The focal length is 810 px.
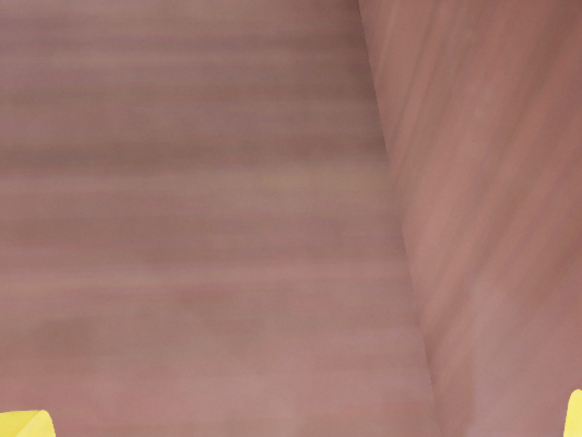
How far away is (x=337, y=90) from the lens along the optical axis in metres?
0.35

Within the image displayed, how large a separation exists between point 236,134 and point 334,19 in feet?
0.27

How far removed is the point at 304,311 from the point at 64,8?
18.3 cm

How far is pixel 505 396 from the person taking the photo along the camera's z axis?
213 mm

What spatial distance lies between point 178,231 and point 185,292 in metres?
0.03

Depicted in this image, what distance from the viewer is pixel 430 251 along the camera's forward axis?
27.5cm

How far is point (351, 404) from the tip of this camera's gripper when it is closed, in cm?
18.0

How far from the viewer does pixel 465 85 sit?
23.7cm

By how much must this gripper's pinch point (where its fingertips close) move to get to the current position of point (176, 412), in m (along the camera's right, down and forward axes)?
(-0.039, 0.038, 0.168)

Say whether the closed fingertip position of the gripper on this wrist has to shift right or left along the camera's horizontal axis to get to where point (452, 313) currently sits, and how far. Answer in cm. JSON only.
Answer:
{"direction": "right", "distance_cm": 4.9}

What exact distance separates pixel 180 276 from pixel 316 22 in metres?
0.15

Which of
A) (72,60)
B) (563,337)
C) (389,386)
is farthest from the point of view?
(72,60)

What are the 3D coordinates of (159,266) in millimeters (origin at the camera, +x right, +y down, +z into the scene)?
(-48, 17, 294)

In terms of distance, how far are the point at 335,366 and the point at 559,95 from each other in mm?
134

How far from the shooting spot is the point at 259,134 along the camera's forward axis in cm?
33.2

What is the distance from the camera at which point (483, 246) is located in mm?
226

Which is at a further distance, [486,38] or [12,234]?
[12,234]

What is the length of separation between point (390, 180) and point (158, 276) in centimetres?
10.1

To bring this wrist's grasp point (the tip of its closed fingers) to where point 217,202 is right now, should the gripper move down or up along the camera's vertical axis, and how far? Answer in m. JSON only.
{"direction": "up", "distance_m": 0.032}

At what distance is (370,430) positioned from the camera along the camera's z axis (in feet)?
0.88

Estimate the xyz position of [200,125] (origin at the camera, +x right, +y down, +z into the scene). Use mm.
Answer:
(-37, -39, 332)

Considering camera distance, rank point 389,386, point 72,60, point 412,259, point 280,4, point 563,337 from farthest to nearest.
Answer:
point 280,4 → point 72,60 → point 412,259 → point 389,386 → point 563,337

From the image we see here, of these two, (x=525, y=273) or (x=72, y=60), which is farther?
(x=72, y=60)

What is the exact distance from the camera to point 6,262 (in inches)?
11.38

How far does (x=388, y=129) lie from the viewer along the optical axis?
1.082 ft

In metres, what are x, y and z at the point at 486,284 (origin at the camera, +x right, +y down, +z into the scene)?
(0.054, 0.018, 0.224)

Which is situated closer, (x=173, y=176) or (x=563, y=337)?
(x=563, y=337)
